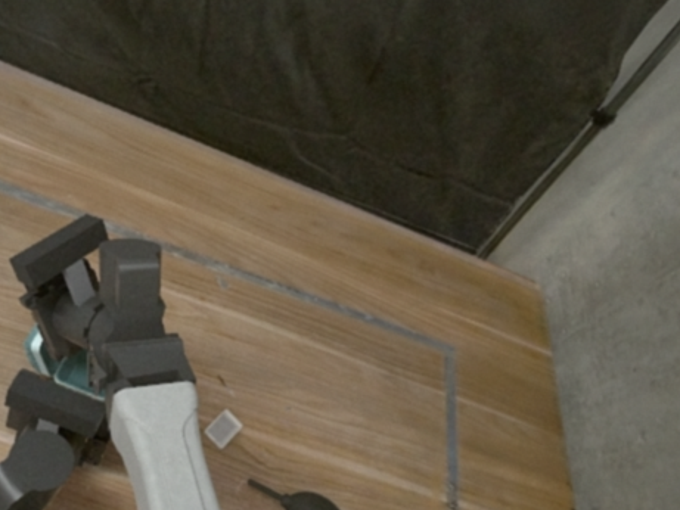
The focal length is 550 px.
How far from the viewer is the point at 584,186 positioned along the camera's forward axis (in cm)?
124.2

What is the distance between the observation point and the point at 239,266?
908 millimetres

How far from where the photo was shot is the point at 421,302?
1046mm

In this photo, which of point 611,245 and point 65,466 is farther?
point 611,245

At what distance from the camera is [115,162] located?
0.916m

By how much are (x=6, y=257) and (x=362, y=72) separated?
644mm

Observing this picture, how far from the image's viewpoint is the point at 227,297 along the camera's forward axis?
0.862m

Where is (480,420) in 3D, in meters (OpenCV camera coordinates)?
(0.227, 0.276, 0.947)

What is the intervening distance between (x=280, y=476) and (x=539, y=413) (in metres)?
0.508

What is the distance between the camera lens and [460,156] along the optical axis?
1.091 m

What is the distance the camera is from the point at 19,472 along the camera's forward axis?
0.427m

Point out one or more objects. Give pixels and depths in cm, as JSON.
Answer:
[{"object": "small translucent case", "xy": [224, 432], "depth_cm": 72.5}]

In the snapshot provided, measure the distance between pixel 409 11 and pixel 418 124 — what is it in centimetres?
21.0

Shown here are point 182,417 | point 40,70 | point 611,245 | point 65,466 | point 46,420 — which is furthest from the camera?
point 611,245

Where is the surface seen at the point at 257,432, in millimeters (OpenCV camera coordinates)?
(-117, 249, 754)

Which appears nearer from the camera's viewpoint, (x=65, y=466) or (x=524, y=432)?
(x=65, y=466)

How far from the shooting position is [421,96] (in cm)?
99.3

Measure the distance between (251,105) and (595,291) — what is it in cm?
71.6
